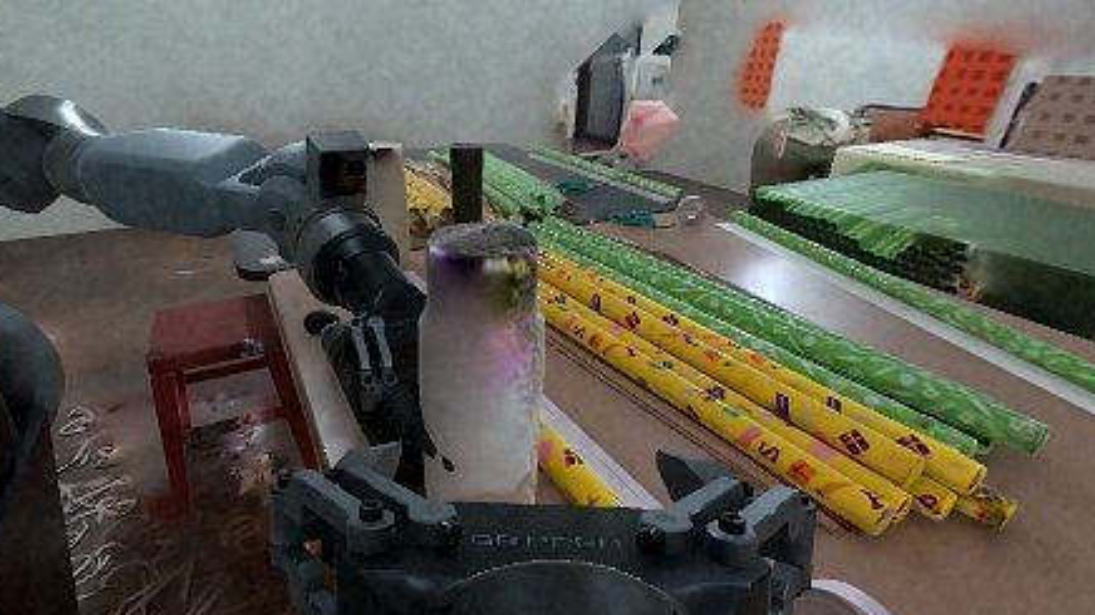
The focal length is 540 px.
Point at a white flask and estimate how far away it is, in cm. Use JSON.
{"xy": [468, 387], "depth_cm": 27.0}
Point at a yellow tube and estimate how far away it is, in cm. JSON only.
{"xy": [794, 412], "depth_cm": 49.4}
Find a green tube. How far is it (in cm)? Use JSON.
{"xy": [636, 181], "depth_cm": 142.1}
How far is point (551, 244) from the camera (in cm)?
87.7
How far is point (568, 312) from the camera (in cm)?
70.1
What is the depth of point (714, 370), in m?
0.561
